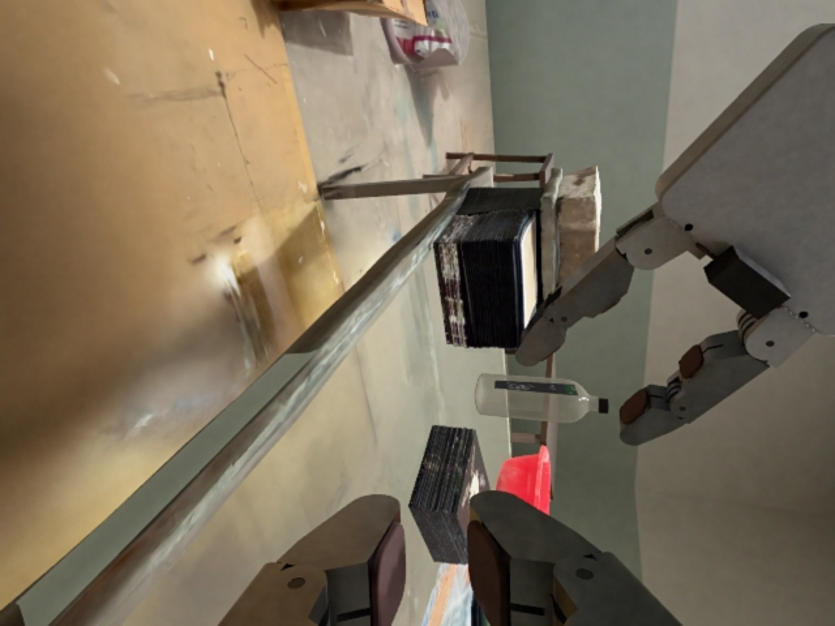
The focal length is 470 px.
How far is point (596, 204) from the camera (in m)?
0.650
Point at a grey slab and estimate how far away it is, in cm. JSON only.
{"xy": [547, 223], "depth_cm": 67.8}
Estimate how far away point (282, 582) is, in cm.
13.7
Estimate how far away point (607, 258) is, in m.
0.341
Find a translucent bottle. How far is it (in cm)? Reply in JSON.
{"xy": [568, 398], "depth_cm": 85.6}
